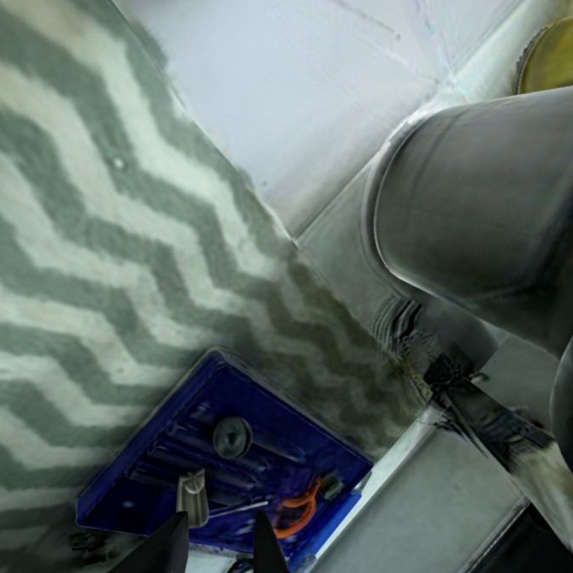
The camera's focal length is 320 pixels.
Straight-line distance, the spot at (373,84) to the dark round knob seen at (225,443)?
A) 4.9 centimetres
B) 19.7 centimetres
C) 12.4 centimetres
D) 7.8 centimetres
C
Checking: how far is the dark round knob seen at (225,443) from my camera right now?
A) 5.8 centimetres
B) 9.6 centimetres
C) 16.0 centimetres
B
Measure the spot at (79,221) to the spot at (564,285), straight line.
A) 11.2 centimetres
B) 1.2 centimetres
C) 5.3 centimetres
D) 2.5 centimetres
A
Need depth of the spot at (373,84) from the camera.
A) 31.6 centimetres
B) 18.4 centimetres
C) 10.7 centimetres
C
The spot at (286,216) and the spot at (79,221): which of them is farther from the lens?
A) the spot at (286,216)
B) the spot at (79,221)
A
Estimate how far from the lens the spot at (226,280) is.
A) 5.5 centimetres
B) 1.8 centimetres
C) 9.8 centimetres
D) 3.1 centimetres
C
